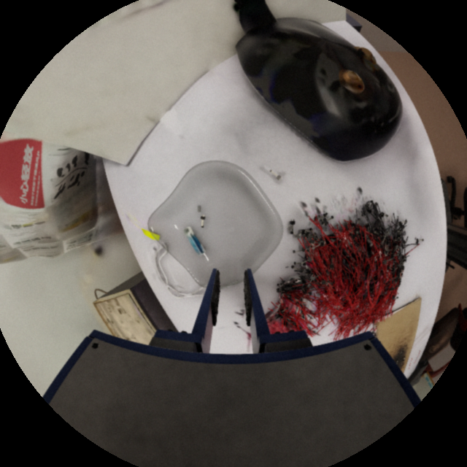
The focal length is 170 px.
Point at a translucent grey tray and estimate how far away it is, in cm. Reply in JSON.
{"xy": [253, 238], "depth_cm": 23.4}
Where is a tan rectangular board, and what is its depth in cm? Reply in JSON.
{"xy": [398, 325], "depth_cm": 19.6}
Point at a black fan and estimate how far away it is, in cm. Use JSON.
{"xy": [325, 82], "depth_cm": 11.6}
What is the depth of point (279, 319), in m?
0.251
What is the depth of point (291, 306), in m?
0.239
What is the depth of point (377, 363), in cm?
4.3
